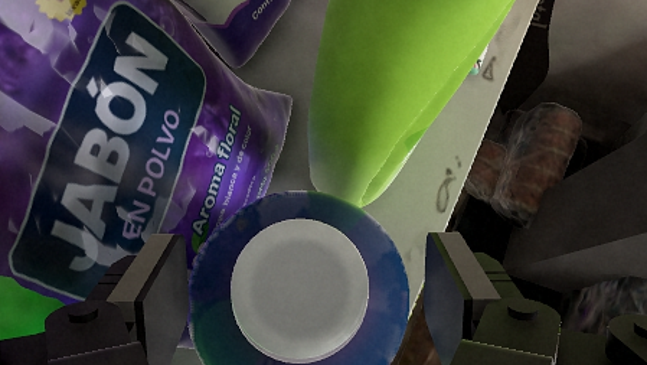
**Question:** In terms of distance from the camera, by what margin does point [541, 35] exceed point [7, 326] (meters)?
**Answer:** 0.939 meters

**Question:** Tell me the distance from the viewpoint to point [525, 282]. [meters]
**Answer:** 1.314 meters

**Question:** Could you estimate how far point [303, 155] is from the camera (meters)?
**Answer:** 0.433 meters

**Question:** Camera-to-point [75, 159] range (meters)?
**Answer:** 0.289 meters

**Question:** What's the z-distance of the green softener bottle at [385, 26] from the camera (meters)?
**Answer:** 0.208 meters

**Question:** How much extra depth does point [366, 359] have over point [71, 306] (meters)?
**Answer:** 0.070 meters

